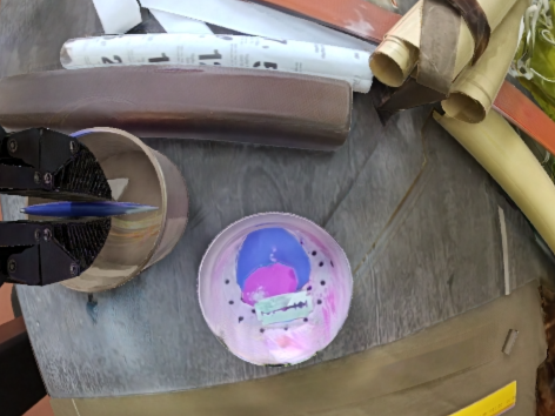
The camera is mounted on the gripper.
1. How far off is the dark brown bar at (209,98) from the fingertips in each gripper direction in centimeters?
right 6.4 centimeters, then up 7.3 centimeters, then forward 3.5 centimeters
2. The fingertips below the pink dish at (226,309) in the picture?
no
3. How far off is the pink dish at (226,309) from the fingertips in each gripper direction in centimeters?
right 7.1 centimeters, then down 7.5 centimeters, then forward 6.9 centimeters
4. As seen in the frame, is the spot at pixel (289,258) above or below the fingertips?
below
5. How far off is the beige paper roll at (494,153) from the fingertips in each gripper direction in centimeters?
right 28.4 centimeters, then up 4.7 centimeters, then forward 4.9 centimeters
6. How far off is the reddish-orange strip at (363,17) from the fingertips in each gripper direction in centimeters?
right 18.1 centimeters, then up 15.5 centimeters, then forward 5.6 centimeters
